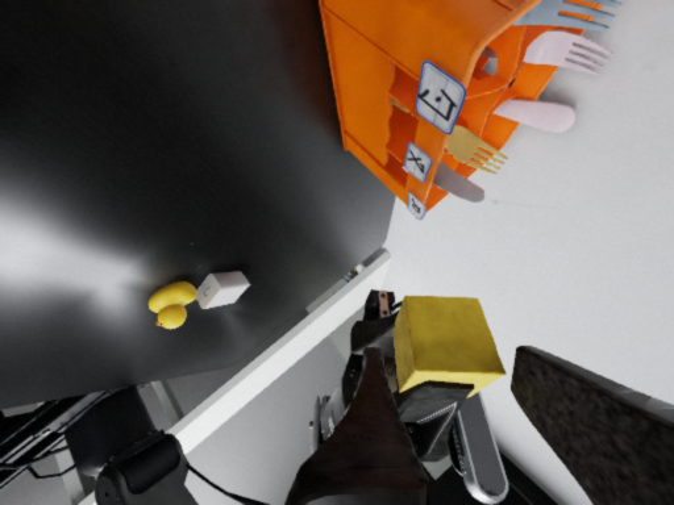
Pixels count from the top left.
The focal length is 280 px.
1. Fingertip proximity: the white pink fork seen at <546, 53> or the white charger plug?
white pink fork
2. would 4 centimetres of forward travel leave the gripper short of the light blue fork seen at <549, 8>
Write 1 for yes and 0 for no.
1
3. Should the gripper go up or down in the onboard camera view so it's aimed squarely at the knife seen at <464, 192>?
up
